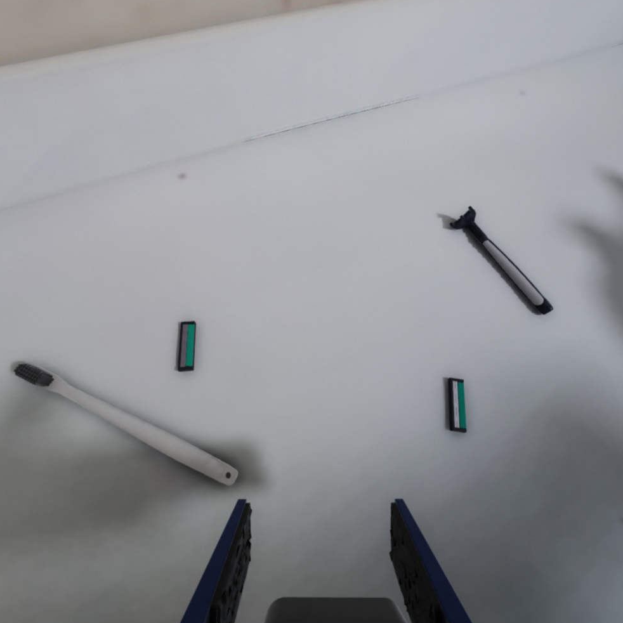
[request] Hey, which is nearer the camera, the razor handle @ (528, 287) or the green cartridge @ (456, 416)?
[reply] green cartridge
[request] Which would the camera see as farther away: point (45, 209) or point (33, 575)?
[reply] point (45, 209)
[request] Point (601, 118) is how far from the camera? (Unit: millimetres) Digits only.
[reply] 387
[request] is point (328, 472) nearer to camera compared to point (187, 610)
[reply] no
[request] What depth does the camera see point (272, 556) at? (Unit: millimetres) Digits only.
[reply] 196
